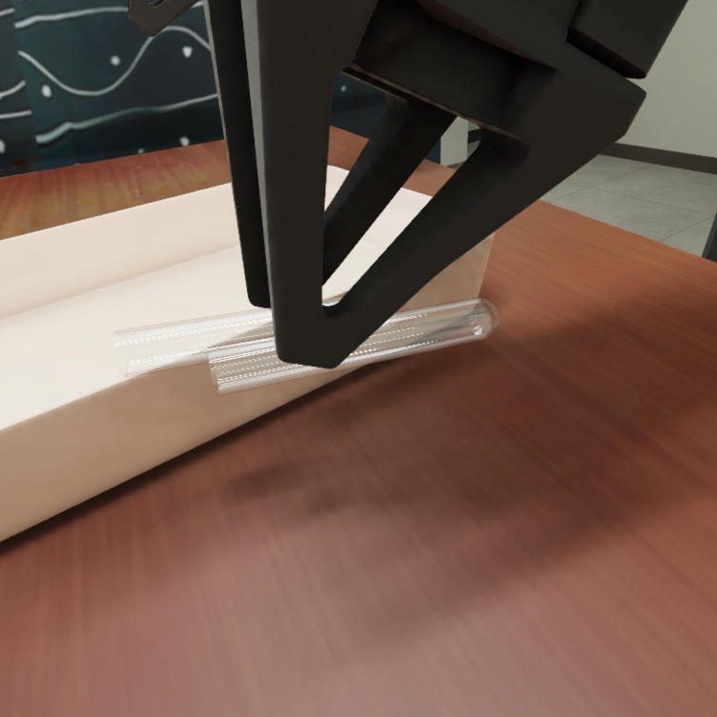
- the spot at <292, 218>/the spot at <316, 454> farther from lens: spot at <316, 454>
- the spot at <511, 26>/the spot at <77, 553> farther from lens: spot at <77, 553>
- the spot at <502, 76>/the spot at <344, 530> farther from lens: spot at <344, 530>
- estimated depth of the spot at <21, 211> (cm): 46
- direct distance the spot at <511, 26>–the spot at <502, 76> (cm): 1
